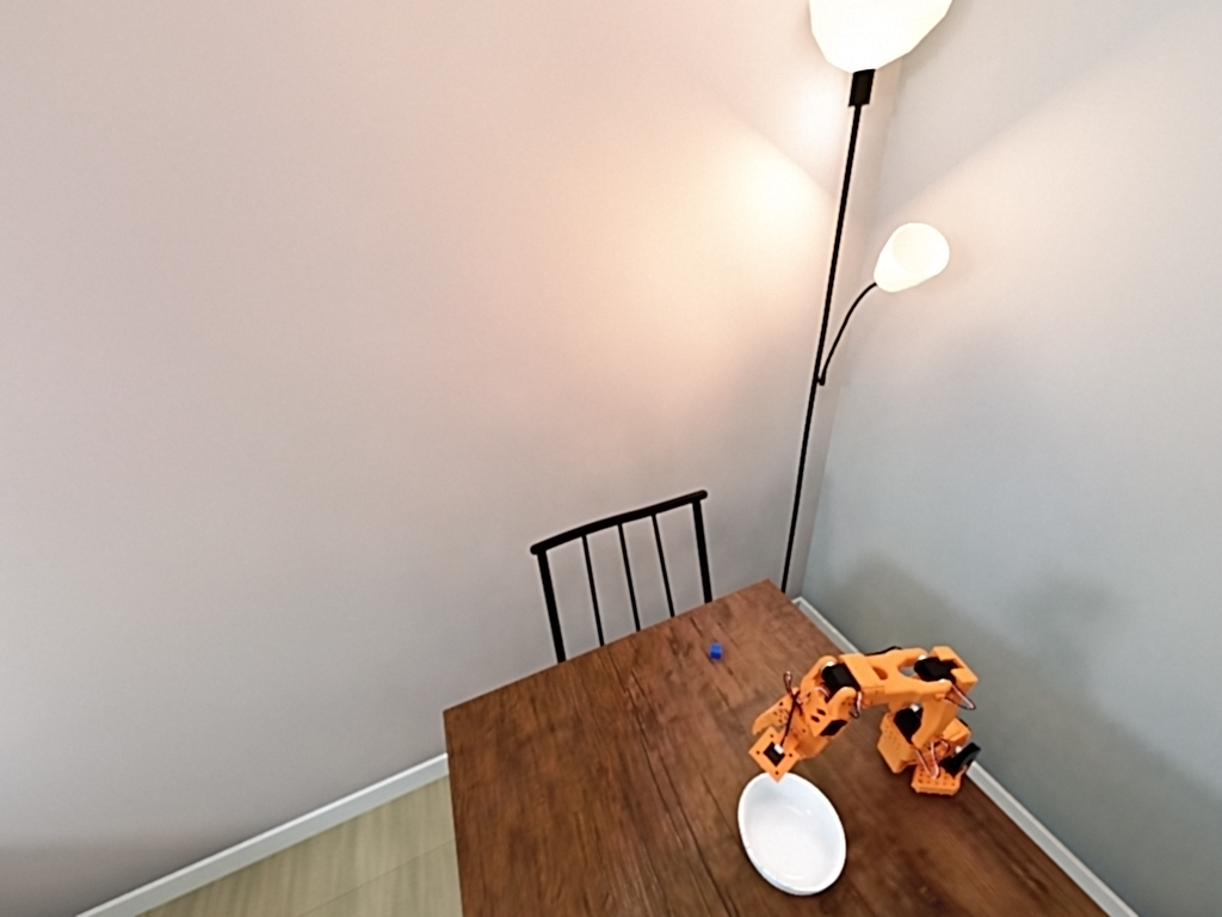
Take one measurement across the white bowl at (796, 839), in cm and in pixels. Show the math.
Real size ≈ 13.8 cm
Opposite edges: (748, 854), (834, 811)
Size in the image = √((834 - 748)² + (854 - 811)²) = 96 px
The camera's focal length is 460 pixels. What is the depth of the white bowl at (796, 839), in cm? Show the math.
Depth = focal length · real size / size in the image = 460 · 13.8 / 96 = 66.1 cm
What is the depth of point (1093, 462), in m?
0.883
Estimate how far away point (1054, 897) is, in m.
0.585
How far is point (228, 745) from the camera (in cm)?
111.4
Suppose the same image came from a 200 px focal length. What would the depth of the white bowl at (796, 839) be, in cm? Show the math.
Depth = focal length · real size / size in the image = 200 · 13.8 / 96 = 28.8 cm
